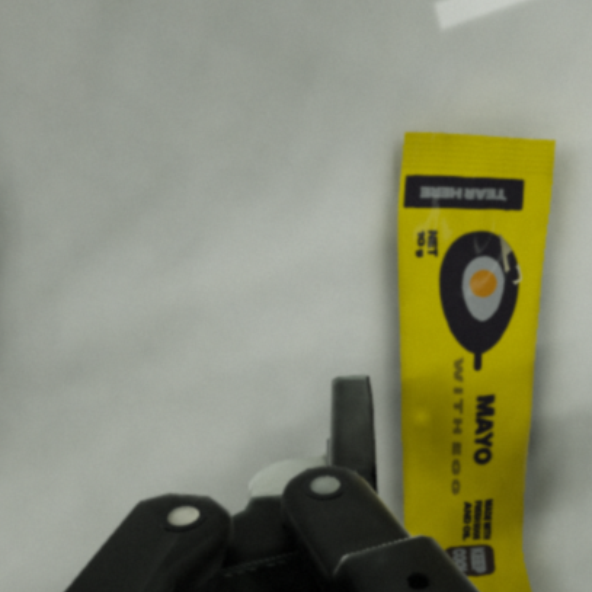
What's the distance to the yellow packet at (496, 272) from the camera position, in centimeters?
17.2 centimeters
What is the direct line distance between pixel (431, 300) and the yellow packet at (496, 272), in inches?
0.5 inches
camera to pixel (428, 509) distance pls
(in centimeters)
18.8 centimeters
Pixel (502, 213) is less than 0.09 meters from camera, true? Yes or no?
no
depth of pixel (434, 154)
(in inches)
6.7 inches
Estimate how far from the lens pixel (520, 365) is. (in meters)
0.177 meters
